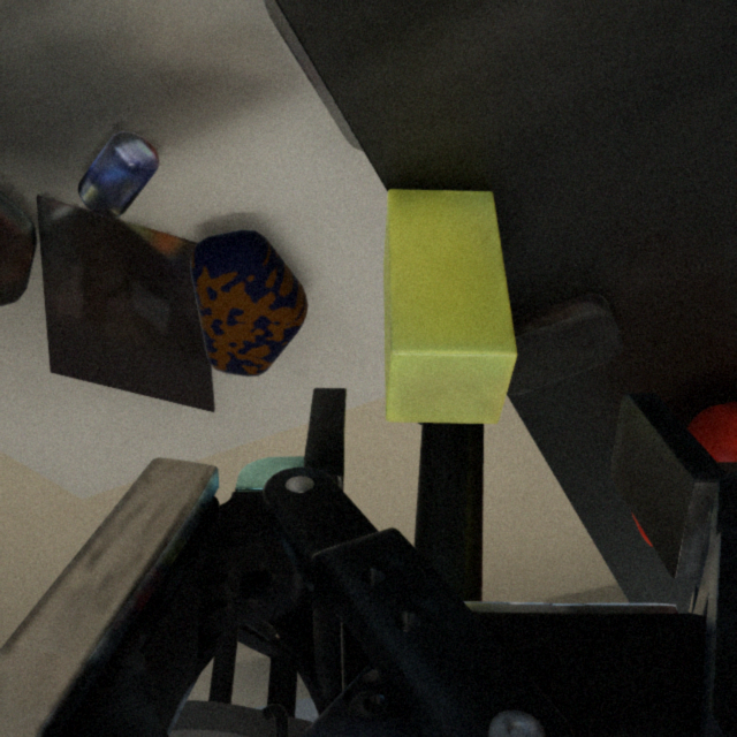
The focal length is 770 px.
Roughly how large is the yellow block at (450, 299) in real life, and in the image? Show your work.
Physical size ≈ 6.5 cm
Edge pixels: (450, 190), (450, 422)
Size in pixels = 422 - 190 = 232 px
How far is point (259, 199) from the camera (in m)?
1.113
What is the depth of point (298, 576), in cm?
12.3
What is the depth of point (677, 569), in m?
0.140
